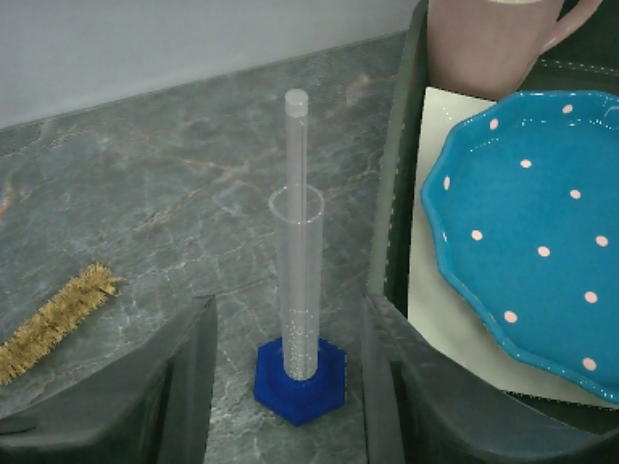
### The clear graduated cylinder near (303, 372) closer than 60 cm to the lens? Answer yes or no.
Yes

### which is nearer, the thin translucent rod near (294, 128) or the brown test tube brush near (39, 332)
The thin translucent rod

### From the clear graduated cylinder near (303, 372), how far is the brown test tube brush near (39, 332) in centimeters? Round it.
16 cm

